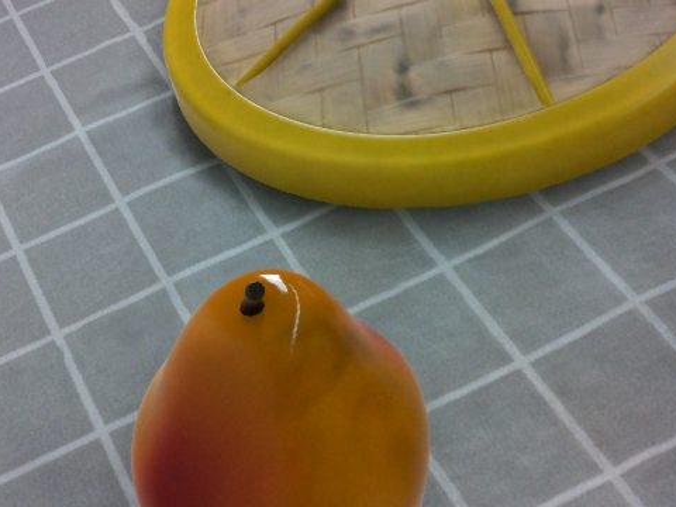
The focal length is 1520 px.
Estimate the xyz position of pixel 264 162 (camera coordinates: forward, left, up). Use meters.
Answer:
(0.507, 0.025, 0.030)

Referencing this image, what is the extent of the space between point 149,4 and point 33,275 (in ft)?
0.500

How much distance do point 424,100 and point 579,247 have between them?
7.4cm

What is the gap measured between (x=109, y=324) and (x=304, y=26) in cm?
12.7

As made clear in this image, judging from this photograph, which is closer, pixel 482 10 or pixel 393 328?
pixel 393 328

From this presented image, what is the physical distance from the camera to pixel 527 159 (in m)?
0.478

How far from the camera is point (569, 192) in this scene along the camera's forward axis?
48.2cm

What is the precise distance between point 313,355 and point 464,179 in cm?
14.9

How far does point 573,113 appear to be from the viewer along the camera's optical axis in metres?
0.482

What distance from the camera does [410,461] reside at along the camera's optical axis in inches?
14.34

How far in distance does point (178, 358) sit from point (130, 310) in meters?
0.131

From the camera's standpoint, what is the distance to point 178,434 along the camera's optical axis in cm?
35.7

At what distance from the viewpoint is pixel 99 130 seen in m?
0.556

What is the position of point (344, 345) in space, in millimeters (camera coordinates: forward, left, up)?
(355, -1, -22)

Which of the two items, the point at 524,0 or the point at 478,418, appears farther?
the point at 524,0

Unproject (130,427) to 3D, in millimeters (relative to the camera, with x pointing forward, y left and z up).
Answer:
(449, 61, -51)

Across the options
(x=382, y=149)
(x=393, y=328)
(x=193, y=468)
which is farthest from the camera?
(x=382, y=149)

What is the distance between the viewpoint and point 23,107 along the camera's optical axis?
0.578 m

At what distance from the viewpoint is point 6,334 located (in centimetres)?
48.9

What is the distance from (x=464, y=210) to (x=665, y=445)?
0.114 metres

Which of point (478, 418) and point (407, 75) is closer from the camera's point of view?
point (478, 418)

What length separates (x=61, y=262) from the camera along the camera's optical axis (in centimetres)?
50.9

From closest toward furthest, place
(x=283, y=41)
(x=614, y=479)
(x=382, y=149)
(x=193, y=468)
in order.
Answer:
(x=193, y=468) → (x=614, y=479) → (x=382, y=149) → (x=283, y=41)
